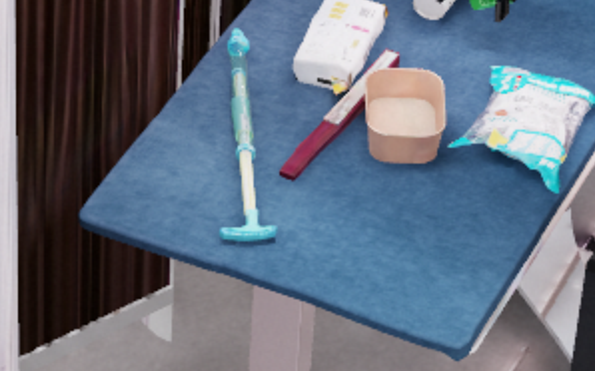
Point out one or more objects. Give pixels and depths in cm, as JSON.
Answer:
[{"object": "light beige bowl", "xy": [404, 138], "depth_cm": 434.8}]

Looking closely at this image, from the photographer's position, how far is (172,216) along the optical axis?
4259mm

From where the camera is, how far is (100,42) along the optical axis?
4619 millimetres

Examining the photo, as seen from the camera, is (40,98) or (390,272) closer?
(390,272)

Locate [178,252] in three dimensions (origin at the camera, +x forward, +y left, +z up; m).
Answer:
(4.203, 0.166, -0.094)

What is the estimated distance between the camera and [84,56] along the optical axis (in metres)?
4.613

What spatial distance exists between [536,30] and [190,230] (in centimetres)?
73.7

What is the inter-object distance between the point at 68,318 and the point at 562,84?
957 millimetres

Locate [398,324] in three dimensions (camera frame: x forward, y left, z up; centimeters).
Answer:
(410.4, -13.8, -19.0)

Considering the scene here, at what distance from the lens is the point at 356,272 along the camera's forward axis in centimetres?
418.5

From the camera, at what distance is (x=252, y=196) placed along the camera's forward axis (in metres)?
4.277

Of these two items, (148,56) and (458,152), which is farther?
(148,56)

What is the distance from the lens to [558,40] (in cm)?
464.3

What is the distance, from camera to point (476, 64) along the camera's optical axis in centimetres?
458.2

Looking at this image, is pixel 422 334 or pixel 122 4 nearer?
pixel 422 334

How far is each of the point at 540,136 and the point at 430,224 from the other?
234mm

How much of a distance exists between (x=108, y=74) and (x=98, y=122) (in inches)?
3.43

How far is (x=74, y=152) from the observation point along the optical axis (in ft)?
15.477
